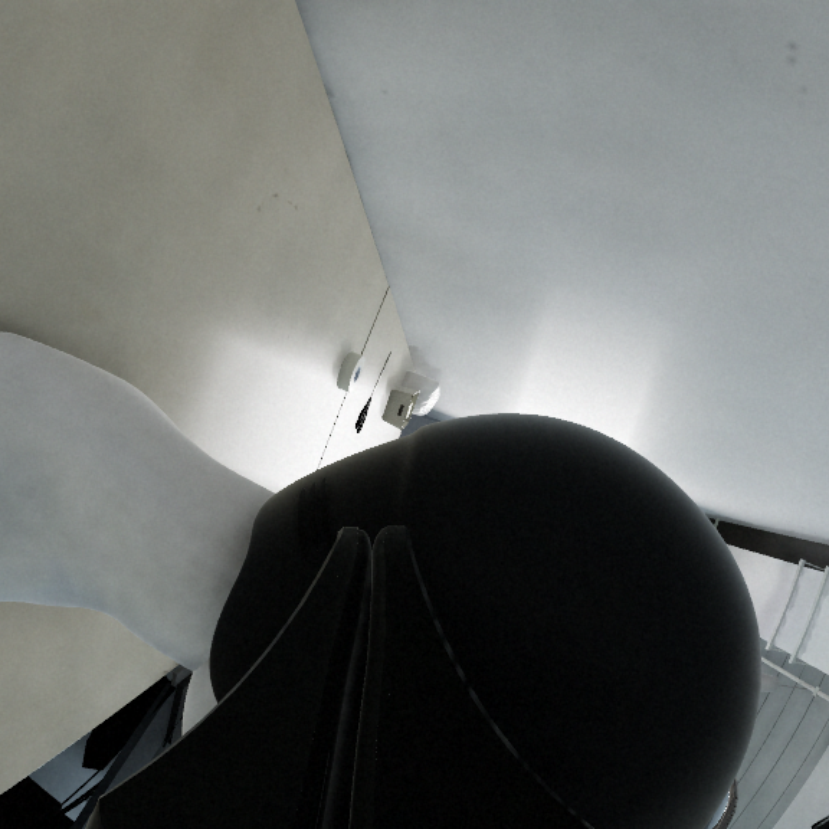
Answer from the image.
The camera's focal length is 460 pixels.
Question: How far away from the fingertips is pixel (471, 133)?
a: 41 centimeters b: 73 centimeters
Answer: a

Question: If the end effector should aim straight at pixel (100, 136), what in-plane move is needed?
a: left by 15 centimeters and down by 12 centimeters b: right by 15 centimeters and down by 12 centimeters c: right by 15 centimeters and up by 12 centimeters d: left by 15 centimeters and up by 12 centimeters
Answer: d

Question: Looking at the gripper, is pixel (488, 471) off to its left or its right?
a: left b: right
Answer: b

